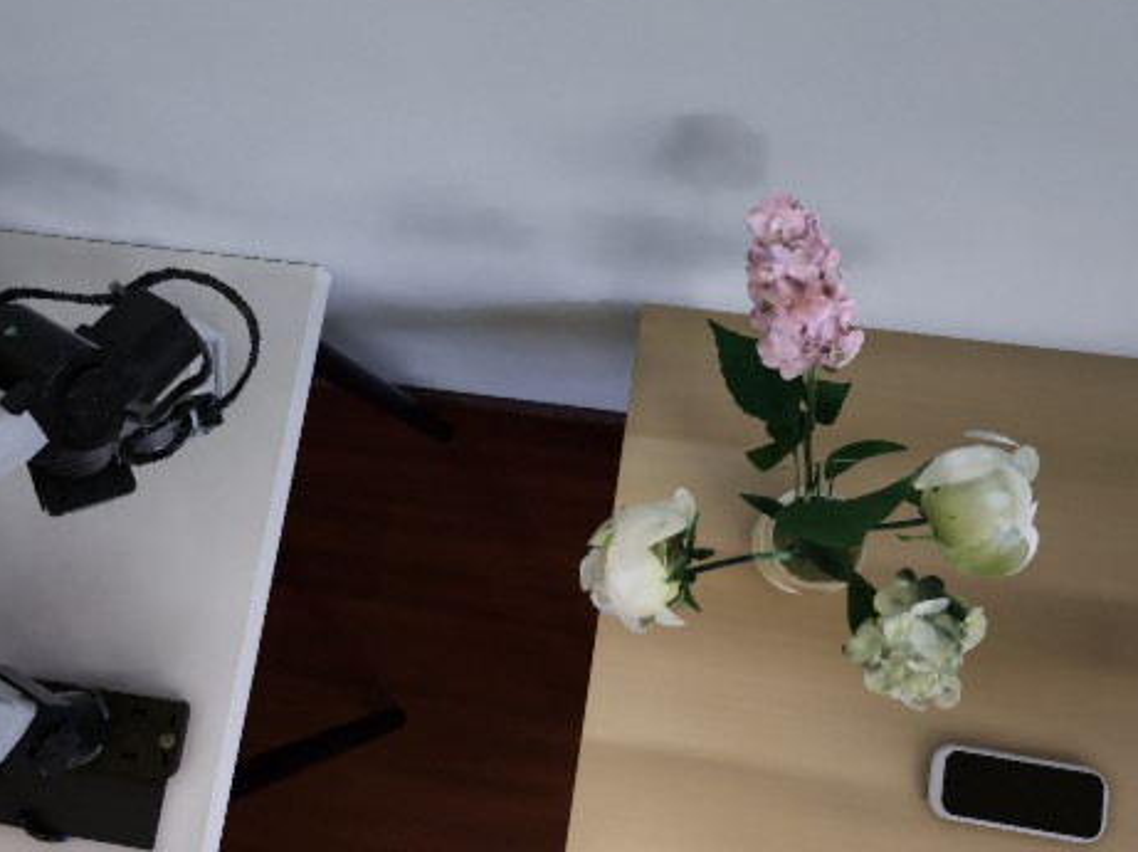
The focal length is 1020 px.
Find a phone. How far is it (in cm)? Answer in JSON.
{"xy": [1062, 806], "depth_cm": 87.1}
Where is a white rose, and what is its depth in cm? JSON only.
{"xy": [657, 559], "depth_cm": 70.5}
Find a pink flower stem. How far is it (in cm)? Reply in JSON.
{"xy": [825, 314], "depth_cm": 58.0}
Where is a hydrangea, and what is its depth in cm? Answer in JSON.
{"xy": [934, 635], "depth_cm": 63.0}
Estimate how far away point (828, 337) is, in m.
0.587
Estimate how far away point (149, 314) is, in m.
0.736
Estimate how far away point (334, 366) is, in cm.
120.3
